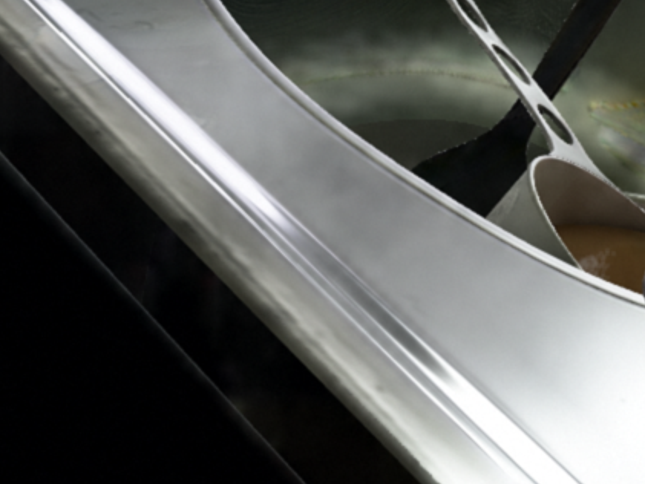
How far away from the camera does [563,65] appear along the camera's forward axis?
3.809 ft

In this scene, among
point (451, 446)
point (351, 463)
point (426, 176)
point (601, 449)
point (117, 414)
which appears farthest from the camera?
point (351, 463)

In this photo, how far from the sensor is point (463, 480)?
70.5 cm

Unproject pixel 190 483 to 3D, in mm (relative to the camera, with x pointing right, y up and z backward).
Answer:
(-45, -82, -852)

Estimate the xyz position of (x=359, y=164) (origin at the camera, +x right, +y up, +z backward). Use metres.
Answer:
(0.014, 0.029, -0.923)

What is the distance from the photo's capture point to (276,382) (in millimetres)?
1684

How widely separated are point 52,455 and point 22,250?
7.8 cm

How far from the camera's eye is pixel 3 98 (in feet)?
5.390

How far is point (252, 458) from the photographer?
2.678 feet

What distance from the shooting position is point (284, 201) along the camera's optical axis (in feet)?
2.919

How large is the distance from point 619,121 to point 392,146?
0.121 metres

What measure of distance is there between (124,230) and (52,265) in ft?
2.836

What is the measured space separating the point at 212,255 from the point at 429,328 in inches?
3.78

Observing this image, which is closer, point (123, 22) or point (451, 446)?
point (451, 446)

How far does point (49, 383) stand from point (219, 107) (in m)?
0.121

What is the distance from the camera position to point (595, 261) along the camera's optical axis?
104.6 centimetres

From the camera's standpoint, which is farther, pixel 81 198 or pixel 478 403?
pixel 81 198

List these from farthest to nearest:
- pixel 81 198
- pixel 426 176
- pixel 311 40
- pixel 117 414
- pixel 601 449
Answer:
pixel 81 198
pixel 311 40
pixel 426 176
pixel 117 414
pixel 601 449

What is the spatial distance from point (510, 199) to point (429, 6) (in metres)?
0.286

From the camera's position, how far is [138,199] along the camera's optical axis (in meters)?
1.762

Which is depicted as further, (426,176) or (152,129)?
(426,176)

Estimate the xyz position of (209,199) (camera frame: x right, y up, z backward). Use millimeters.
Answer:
(-37, 14, -806)

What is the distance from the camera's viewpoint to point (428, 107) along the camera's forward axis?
1.251m
